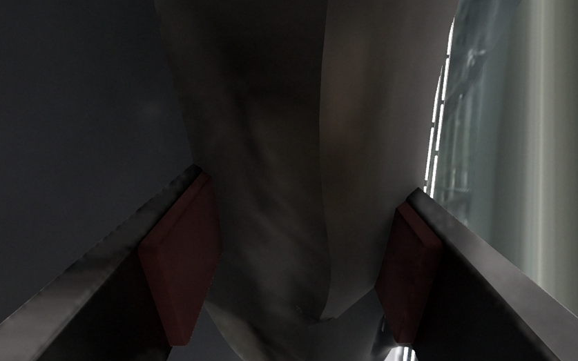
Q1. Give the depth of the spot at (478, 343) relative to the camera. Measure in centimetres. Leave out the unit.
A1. 2.8

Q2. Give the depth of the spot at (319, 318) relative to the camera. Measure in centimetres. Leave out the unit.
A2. 4.9

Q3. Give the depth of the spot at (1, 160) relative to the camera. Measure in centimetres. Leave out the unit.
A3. 6.7

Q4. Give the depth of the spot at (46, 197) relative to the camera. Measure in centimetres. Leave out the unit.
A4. 7.7

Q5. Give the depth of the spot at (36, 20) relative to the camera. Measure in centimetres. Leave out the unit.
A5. 6.9

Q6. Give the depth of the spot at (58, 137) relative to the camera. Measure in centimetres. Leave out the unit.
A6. 7.7

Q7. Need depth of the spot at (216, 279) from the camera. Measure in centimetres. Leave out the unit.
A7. 7.4

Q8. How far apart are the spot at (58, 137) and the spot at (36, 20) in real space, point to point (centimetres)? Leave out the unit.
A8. 3.2

